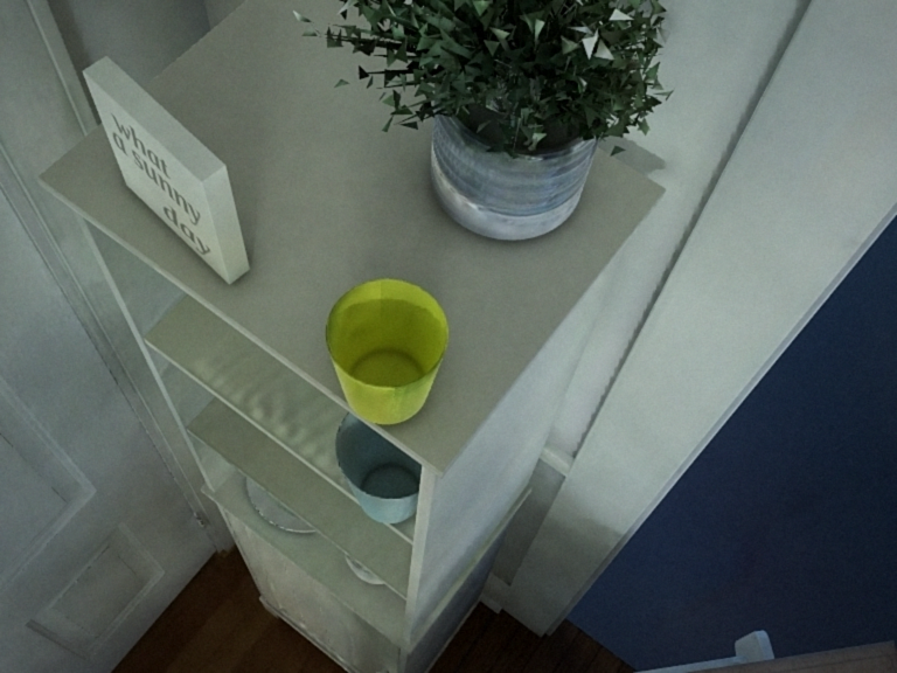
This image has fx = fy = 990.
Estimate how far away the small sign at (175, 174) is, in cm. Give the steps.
True size: about 14.1 cm
Edges: (89, 91), (243, 241)
Size in pixels = sqrt((243 - 89)^2 + (241 - 91)^2) = 215 px
Depth = focal length * true size / size in pixels = 990 * 14.1 / 215 = 64.9 cm
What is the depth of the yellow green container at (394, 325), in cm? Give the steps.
True size: about 9.6 cm
Edges: (367, 281), (415, 412)
Size in pixels = sqrt((415 - 367)^2 + (412 - 281)^2) = 140 px
Depth = focal length * true size / size in pixels = 990 * 9.6 / 140 = 67.9 cm
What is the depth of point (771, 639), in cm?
222.2
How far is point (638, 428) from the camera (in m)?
1.155
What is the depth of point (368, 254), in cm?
74.6
